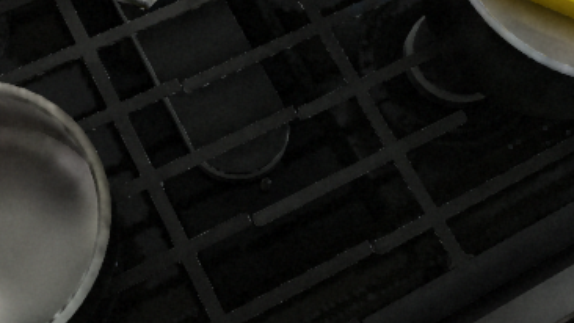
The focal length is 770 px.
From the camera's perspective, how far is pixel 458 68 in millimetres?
503

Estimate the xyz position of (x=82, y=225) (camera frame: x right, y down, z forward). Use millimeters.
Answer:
(-123, 38, 464)

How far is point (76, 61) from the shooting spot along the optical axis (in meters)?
0.570

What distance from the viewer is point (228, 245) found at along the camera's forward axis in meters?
0.543

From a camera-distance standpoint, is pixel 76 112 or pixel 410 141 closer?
pixel 410 141

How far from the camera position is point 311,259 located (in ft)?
1.780

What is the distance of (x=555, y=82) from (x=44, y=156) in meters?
0.310

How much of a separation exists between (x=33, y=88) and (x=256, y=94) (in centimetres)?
16.5

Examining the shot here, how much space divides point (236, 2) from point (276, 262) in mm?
203

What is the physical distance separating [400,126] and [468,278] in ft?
0.453

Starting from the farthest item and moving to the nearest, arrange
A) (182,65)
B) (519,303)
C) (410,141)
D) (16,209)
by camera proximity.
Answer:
1. (182,65)
2. (410,141)
3. (16,209)
4. (519,303)

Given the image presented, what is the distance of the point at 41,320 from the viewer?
44.7cm

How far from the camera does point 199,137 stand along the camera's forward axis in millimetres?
535

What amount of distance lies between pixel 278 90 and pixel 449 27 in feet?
0.485

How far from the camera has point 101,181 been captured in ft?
1.322

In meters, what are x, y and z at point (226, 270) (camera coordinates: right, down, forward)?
(-0.042, 0.075, 0.538)

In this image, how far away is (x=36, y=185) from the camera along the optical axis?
46.8 cm

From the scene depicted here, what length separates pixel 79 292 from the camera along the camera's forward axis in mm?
387

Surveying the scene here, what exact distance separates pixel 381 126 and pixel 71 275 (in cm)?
21.9

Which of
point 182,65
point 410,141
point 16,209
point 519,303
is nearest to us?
point 519,303

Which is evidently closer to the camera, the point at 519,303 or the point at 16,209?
the point at 519,303

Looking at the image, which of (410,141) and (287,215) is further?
(287,215)

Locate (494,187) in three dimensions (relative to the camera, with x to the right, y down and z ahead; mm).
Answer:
(137, 17, 512)
